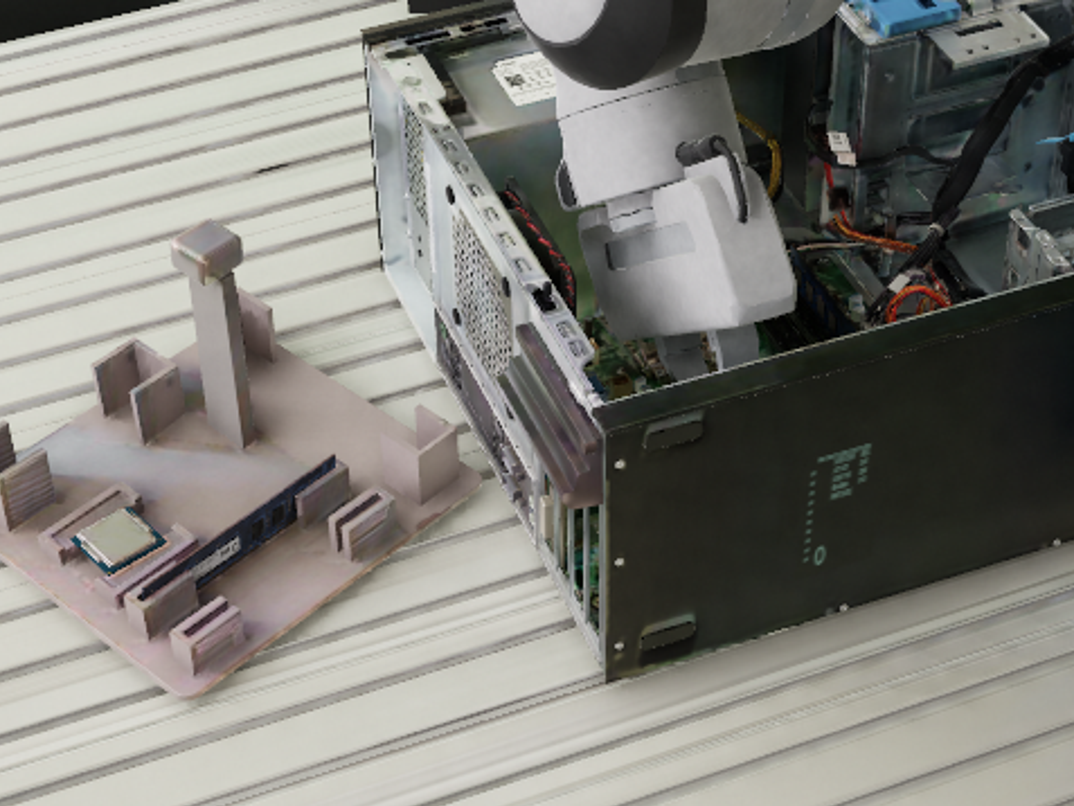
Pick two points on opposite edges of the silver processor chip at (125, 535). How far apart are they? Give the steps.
Physical size ≈ 3.7 cm
Opposite edges: (88, 557), (148, 523)
Size in the image = √((148 − 88)² + (557 − 523)²) = 69 px
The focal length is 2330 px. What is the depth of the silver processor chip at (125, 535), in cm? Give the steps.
Depth = focal length × physical size ÷ size in the image = 2330 × 3.7 ÷ 69 = 124.9 cm
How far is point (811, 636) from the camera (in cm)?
119.2
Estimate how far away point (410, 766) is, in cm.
113.8
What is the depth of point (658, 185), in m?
1.150
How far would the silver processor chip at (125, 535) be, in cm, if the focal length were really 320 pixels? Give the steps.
Depth = focal length × physical size ÷ size in the image = 320 × 3.7 ÷ 69 = 17.2 cm
